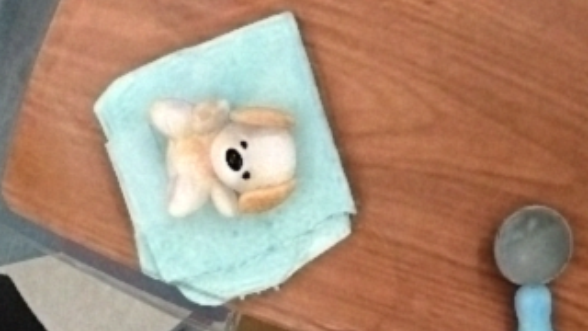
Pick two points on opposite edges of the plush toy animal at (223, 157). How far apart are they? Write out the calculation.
True size ~ 5.7 cm
Opposite edges: (165, 157), (295, 157)
Size in the image = 295 - 165 = 130 px
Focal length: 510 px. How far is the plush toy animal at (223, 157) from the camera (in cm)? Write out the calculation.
Distance = focal length * true size / size in the image = 510 * 5.7 / 130 = 22.4 cm
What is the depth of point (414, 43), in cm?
24.0
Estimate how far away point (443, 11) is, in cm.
23.9
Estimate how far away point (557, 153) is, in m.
0.237
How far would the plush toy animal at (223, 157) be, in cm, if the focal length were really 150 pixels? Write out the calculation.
Distance = focal length * true size / size in the image = 150 * 5.7 / 130 = 6.6 cm
